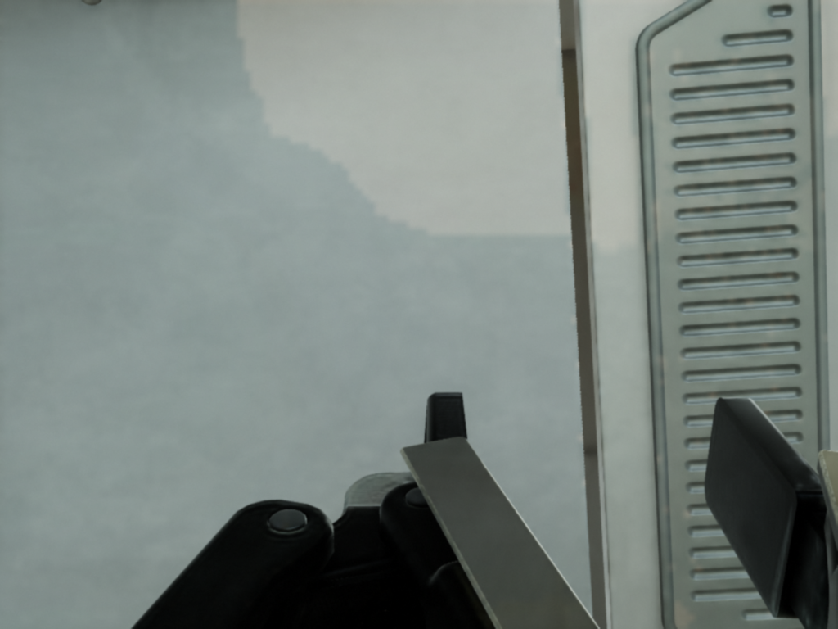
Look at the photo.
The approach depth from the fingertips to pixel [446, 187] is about 7.8cm.
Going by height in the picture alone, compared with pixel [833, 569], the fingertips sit higher.
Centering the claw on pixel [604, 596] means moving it 3.9cm right and 13.8cm down.
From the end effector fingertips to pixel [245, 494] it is 11.4cm.
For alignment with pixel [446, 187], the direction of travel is left.
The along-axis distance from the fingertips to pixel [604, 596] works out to 14.2cm.
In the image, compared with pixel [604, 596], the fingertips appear higher.
